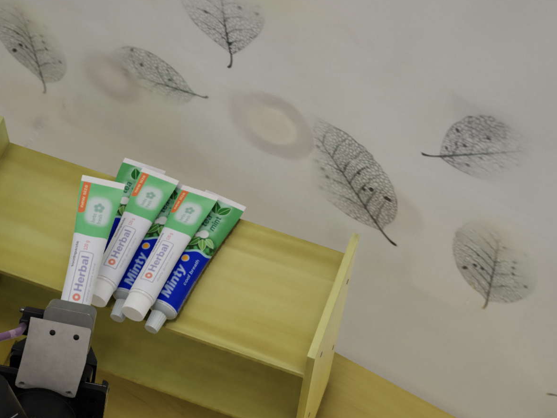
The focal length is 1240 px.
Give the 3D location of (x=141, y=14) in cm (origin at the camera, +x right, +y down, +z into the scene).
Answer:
(-14.4, -20.4, 130.7)

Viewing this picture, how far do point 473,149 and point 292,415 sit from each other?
421 millimetres

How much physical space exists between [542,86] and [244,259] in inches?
15.94

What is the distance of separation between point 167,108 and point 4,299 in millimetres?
312

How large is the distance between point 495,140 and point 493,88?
68 millimetres

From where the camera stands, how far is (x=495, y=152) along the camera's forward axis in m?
1.179

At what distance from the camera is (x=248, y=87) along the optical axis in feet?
4.258

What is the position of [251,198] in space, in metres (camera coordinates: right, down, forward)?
(-0.032, -0.012, 1.466)

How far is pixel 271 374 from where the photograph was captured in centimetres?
146.3

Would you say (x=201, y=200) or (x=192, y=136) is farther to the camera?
(x=192, y=136)

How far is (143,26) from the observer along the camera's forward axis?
1321 mm

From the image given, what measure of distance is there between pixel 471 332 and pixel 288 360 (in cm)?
26.6

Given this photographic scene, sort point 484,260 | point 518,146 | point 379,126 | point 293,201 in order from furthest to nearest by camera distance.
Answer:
point 293,201 → point 484,260 → point 379,126 → point 518,146

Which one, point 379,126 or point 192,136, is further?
point 192,136

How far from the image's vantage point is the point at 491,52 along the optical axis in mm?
1085

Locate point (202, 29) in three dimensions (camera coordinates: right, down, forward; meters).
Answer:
(-0.077, -0.182, 1.263)

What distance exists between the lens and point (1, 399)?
949 mm

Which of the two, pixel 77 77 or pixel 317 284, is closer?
pixel 317 284

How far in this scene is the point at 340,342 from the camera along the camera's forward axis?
1630 millimetres

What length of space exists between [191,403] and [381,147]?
0.528m

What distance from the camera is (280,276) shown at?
1333mm

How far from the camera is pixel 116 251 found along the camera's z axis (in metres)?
1.285

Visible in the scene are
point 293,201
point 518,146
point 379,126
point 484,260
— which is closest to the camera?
point 518,146
